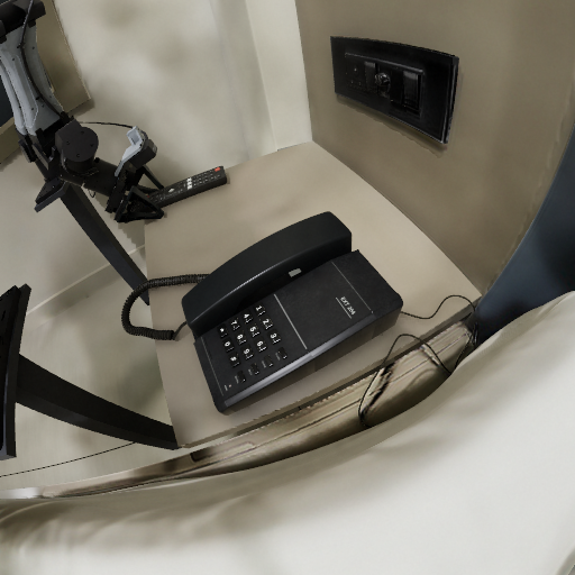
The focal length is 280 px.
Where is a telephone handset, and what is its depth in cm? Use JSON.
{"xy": [257, 267], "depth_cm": 26.4}
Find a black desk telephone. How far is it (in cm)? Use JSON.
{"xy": [329, 320], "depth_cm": 24.4}
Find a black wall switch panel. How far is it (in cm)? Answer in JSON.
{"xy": [354, 82], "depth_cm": 31.1}
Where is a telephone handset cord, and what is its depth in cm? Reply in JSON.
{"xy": [163, 336], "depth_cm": 29.9}
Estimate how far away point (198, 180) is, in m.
0.475
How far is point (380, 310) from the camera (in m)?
0.239
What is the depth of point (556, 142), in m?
0.124
